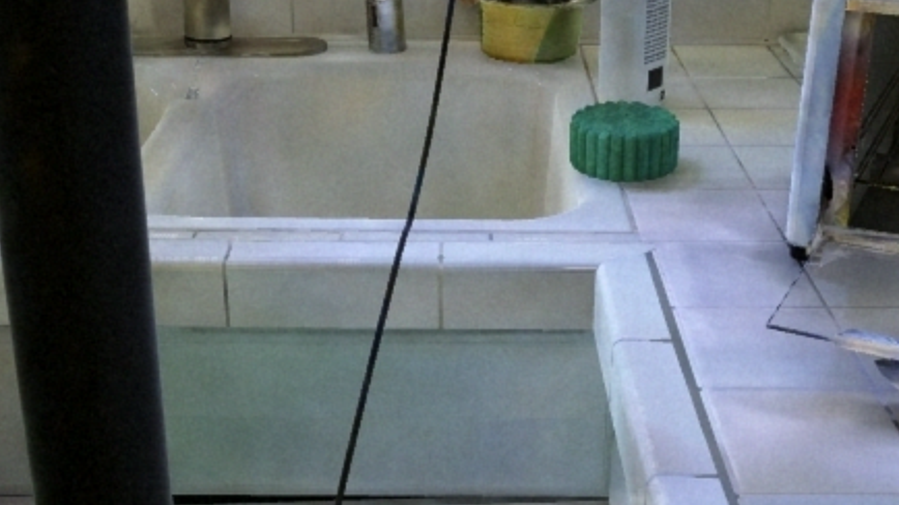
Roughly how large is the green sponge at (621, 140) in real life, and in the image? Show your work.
Actual span ≈ 9.2 cm
Endpoints: (570, 140), (678, 140)
Span in the image = 678 − 570 = 108 px
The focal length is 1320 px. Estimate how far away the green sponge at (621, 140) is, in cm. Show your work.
Distance = focal length × actual span / span in the image = 1320 × 9.2 / 108 = 112.4 cm
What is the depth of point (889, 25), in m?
0.938
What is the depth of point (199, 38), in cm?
144.7
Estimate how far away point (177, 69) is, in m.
1.420
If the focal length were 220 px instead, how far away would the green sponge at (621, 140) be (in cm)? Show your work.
Distance = focal length × actual span / span in the image = 220 × 9.2 / 108 = 18.7 cm
